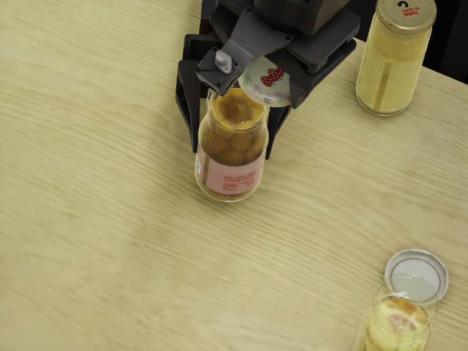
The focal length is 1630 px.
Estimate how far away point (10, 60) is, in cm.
159.4
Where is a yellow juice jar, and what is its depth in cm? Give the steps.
Location: (381, 89)
Edge pixels: (362, 59), (418, 74)
Apparent span = sqrt((418 - 362)^2 + (74 - 59)^2) = 58 px
Real span: about 5.6 cm
Distance from the camera = focal length * real span / apparent span = 1630 * 5.6 / 58 = 157.4 cm
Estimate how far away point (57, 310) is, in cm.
145.2
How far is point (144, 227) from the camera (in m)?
1.50
